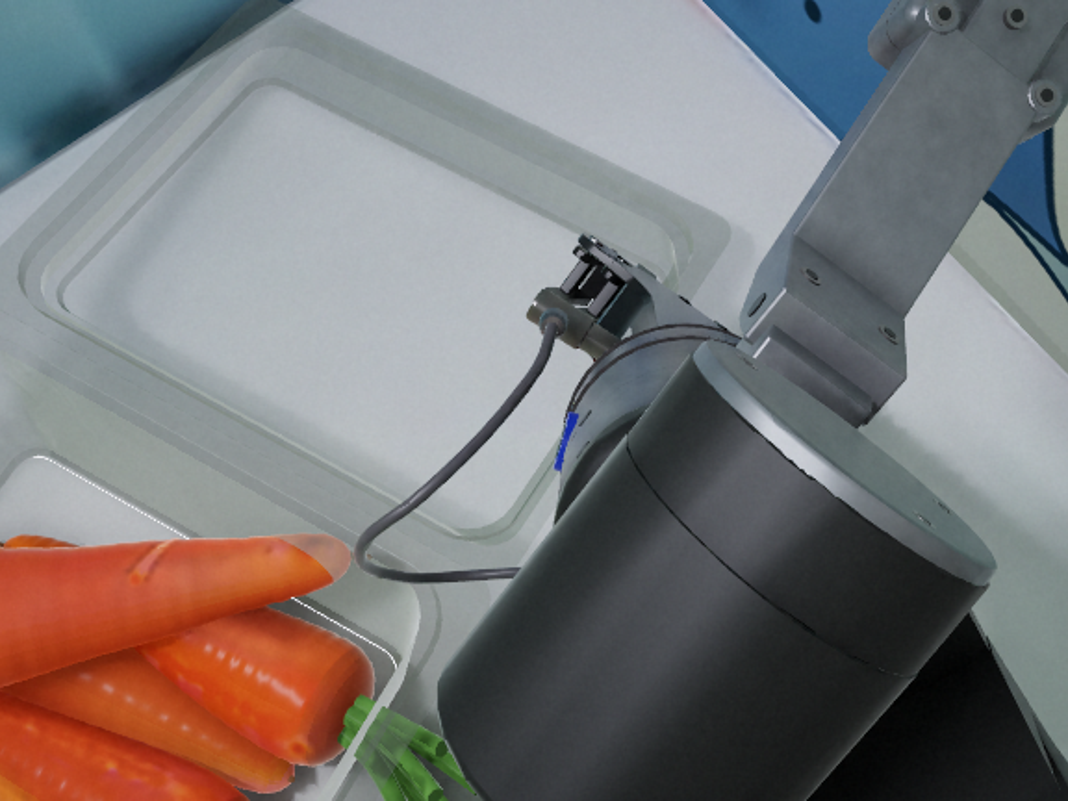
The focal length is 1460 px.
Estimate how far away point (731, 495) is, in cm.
20.9
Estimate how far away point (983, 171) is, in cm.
31.1
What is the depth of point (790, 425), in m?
0.208
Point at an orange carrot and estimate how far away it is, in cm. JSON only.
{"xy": [288, 712], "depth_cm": 46.8}
